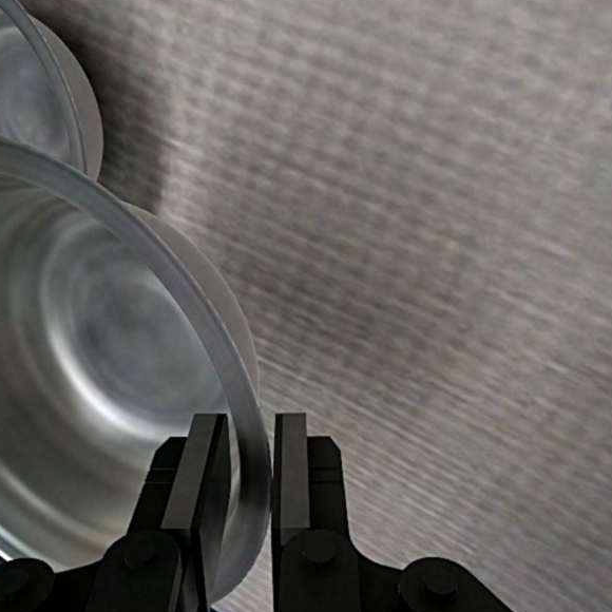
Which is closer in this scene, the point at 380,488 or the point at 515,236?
the point at 515,236

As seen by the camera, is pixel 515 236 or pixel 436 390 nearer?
pixel 515 236

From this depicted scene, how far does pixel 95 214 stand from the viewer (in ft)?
0.428

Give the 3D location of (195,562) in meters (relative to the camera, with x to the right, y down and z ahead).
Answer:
(-0.019, 0.045, 0.112)

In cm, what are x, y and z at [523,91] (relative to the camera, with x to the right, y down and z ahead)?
(7.1, -7.0, 21.5)

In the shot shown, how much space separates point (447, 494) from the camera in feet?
0.951

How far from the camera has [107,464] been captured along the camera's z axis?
0.211m

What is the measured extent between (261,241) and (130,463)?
11.1 cm

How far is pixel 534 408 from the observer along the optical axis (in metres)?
0.256

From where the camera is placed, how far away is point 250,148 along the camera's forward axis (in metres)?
0.264

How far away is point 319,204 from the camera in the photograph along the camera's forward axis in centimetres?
26.1

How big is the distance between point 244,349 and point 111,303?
0.196ft

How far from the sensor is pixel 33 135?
1.008ft

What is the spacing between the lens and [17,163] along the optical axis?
134mm

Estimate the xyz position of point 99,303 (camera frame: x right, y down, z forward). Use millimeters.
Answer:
(-63, -1, 200)

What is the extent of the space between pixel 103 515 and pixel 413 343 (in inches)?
5.35

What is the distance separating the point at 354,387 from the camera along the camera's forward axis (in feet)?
0.947

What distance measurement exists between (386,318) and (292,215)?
5.7cm

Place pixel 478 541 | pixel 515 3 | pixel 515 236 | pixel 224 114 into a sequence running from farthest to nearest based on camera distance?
pixel 478 541 > pixel 224 114 > pixel 515 236 > pixel 515 3

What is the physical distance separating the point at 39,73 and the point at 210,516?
0.244 m

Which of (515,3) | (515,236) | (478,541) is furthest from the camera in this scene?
(478,541)

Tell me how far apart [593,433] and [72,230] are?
0.660 ft
